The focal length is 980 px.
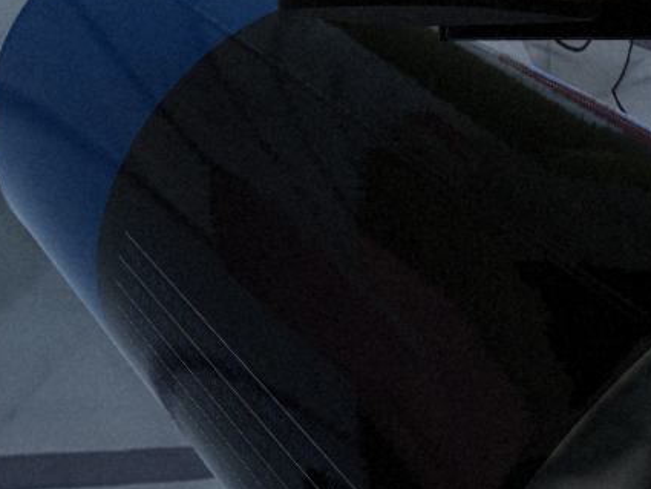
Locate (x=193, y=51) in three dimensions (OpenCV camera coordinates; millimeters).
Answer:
(-16, -24, 122)

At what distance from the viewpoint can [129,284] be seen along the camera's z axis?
0.391 feet

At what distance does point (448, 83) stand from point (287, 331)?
0.107ft

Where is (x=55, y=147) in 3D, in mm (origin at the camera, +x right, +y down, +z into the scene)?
(-37, -13, 133)

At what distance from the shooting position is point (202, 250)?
0.107 meters

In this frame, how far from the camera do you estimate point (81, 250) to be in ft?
0.426

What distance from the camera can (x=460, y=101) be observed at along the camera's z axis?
10.3cm

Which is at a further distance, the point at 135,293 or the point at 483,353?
the point at 135,293

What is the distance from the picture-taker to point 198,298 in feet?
0.351

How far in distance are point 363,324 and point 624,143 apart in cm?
3.2

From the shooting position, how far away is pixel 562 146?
96mm

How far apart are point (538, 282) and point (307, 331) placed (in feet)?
0.075

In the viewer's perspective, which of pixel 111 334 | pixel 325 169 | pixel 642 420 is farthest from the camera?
pixel 111 334

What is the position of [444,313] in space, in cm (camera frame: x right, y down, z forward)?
(1.0, 0.6, 8.6)

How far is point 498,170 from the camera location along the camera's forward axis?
0.309ft

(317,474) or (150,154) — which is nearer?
(317,474)

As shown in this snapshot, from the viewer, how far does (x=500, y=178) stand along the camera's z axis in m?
0.093

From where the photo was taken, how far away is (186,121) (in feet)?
0.379

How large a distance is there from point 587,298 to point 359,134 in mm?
32

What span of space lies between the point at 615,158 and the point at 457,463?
0.111 ft

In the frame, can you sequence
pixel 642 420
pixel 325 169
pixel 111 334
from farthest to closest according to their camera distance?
pixel 111 334 > pixel 325 169 > pixel 642 420

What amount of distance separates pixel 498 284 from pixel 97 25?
0.075 meters

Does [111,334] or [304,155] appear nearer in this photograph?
[304,155]
